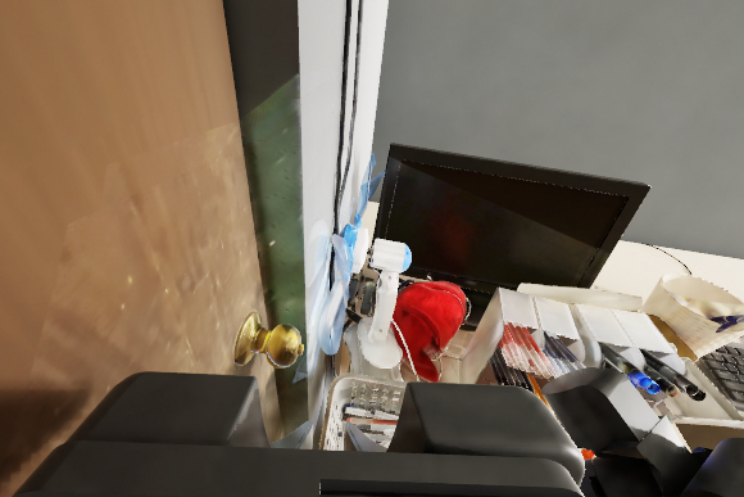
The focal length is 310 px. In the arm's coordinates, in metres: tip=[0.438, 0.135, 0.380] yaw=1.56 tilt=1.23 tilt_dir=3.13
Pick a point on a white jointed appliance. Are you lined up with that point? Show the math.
White jointed appliance: pixel (367, 346)
Going straight down, the gripper lands: below the picture
Offset right in the picture ≈ 0.060 m
Offset up in the picture ≈ 0.243 m
Picture right, in the arm's axes = (cos(yaw), sin(yaw)) = (cos(1.56), sin(1.56)) = (0.011, 1.000)
Picture up, in the arm's axes = (-sin(yaw), cos(yaw)) = (-1.000, 0.011)
Move = offset right · picture right + offset up · picture up = 0.060 · (0.011, 1.000) + 0.243 · (-1.000, 0.011) = (-0.242, 0.063) m
New position = tip + move = (0.438, 0.135) + (-0.242, 0.063) = (0.196, 0.198) m
Distance to move = √((-0.242)² + 0.063²) = 0.250 m
Lined up (within 0.02 m)? 0.250 ≥ 0.02, so no
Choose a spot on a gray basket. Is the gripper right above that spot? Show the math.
Gray basket: pixel (343, 385)
Going straight down, the gripper lands: below the picture
Offset right in the picture ≈ 0.021 m
Offset up in the picture ≈ 0.183 m
Picture right, in the arm's axes = (cos(yaw), sin(yaw)) = (cos(1.56), sin(1.56)) = (0.011, 1.000)
Picture up, in the arm's axes = (-sin(yaw), cos(yaw)) = (-1.000, 0.011)
Move = offset right · picture right + offset up · picture up = 0.021 · (0.011, 1.000) + 0.183 · (-1.000, 0.011) = (-0.183, 0.023) m
New position = tip + move = (0.438, 0.135) + (-0.183, 0.023) = (0.255, 0.158) m
Distance to move = √((-0.183)² + 0.023²) = 0.184 m
Lined up (within 0.02 m)? 0.184 ≥ 0.02, so no
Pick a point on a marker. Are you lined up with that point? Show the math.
Marker: pixel (629, 367)
Going straight down, the gripper lands: below the picture
Offset right in the picture ≈ 0.361 m
Offset up in the picture ≈ 0.151 m
Picture right, in the arm's axes = (cos(yaw), sin(yaw)) = (cos(1.56), sin(1.56)) = (0.011, 1.000)
Picture up, in the arm's axes = (-sin(yaw), cos(yaw)) = (-1.000, 0.011)
Move = offset right · picture right + offset up · picture up = 0.361 · (0.011, 1.000) + 0.151 · (-1.000, 0.011) = (-0.147, 0.363) m
New position = tip + move = (0.438, 0.135) + (-0.147, 0.363) = (0.291, 0.498) m
Distance to move = √((-0.147)² + 0.363²) = 0.392 m
Lined up (within 0.02 m)? 0.392 ≥ 0.02, so no
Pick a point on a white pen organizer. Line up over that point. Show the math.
White pen organizer: pixel (493, 319)
Going straight down, the gripper lands: below the picture
Offset right in the picture ≈ 0.239 m
Offset up in the picture ≈ 0.238 m
Picture right, in the arm's axes = (cos(yaw), sin(yaw)) = (cos(1.56), sin(1.56)) = (0.011, 1.000)
Picture up, in the arm's axes = (-sin(yaw), cos(yaw)) = (-1.000, 0.011)
Move = offset right · picture right + offset up · picture up = 0.239 · (0.011, 1.000) + 0.238 · (-1.000, 0.011) = (-0.235, 0.242) m
New position = tip + move = (0.438, 0.135) + (-0.235, 0.242) = (0.203, 0.377) m
Distance to move = √((-0.235)² + 0.242²) = 0.337 m
Lined up before moving (within 0.02 m)? 0.337 ≥ 0.02, so no
